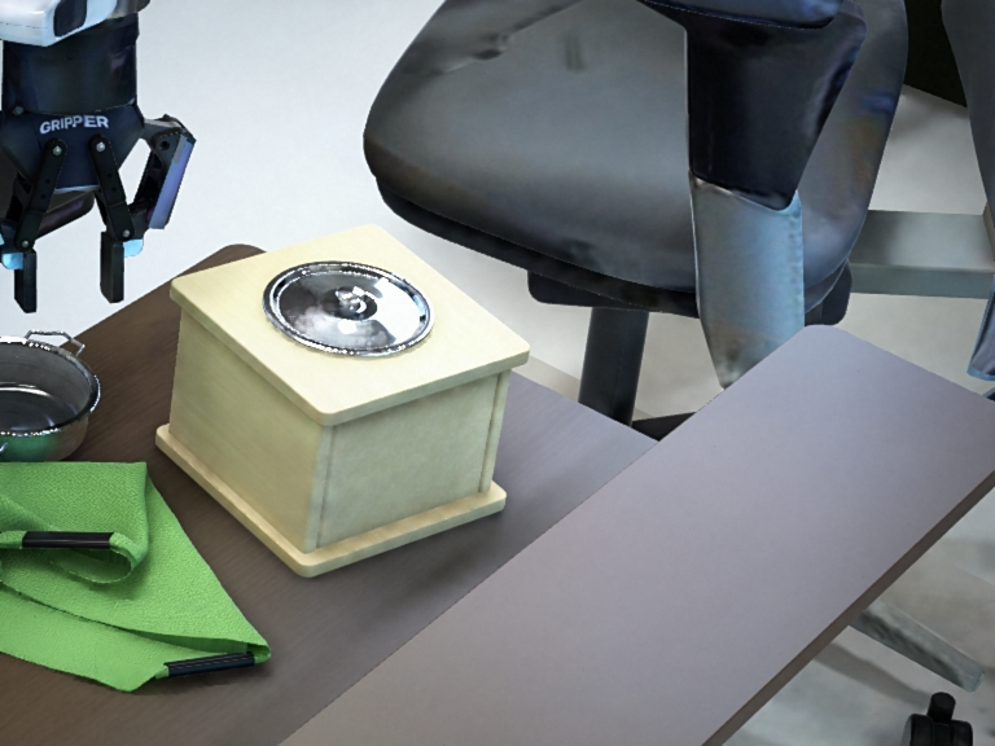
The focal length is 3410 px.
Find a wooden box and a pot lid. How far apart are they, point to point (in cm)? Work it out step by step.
Wooden box: at (420, 468), depth ~ 191.7 cm
Pot lid: at (384, 316), depth ~ 191.0 cm
Gap across the image ~ 8.8 cm
Depth gap = 191.7 - 191.0 = 0.7 cm
Total distance = sqrt(gap across the image**2 + depth gap**2) = sqrt(8.8**2 + 0.7**2) = 8.8 cm
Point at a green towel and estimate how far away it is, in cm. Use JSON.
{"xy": [88, 573], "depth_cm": 184.8}
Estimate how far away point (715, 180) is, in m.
2.474
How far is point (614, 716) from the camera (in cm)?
162.0
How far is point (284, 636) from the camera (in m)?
1.840
